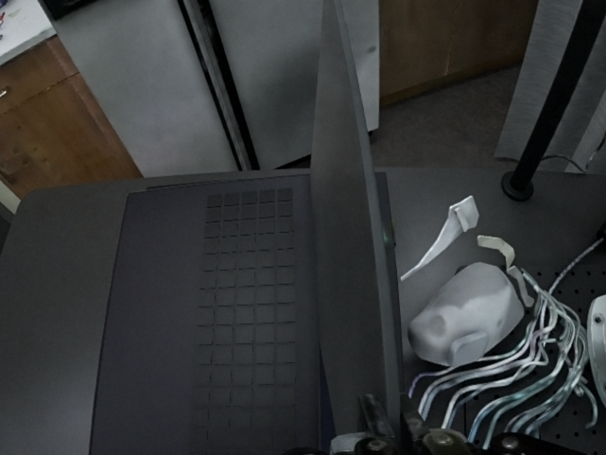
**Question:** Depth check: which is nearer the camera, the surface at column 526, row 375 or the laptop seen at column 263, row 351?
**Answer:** the laptop seen at column 263, row 351

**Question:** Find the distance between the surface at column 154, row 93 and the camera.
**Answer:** 1182 millimeters

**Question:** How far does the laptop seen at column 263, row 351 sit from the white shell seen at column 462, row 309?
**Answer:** 200 millimeters

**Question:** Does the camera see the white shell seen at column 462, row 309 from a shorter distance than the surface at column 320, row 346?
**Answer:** no

